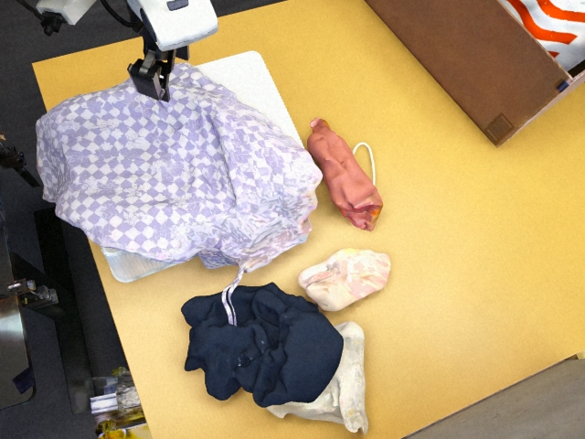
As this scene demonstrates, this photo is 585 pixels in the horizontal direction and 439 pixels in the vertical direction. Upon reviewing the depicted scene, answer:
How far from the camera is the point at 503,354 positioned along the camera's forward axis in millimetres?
1019

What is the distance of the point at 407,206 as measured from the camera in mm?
1084

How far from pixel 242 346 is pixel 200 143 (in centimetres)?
33.7

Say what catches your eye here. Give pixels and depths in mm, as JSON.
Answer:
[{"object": "dark navy clothing", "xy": [277, 351], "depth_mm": 846}, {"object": "peach cloth", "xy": [356, 273], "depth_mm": 972}, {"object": "salmon-red crumpled fabric", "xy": [339, 184], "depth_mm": 994}]

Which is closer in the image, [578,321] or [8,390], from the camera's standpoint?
[8,390]

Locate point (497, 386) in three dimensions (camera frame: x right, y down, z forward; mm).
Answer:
(379, 308, 999)

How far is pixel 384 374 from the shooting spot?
0.977 meters

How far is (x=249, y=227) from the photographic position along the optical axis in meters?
0.869

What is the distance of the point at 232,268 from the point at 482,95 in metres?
0.606

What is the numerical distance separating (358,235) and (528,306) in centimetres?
36.1

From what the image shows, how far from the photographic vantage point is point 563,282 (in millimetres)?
1081

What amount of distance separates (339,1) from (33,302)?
0.882m

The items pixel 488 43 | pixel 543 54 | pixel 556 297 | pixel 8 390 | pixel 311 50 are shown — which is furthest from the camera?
pixel 311 50

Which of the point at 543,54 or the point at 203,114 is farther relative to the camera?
the point at 543,54

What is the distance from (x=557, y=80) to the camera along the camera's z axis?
3.027ft

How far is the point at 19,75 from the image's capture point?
6.033ft

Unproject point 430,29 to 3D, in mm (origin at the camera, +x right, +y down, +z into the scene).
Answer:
(282, -386, 1100)

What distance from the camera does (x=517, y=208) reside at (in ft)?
3.667
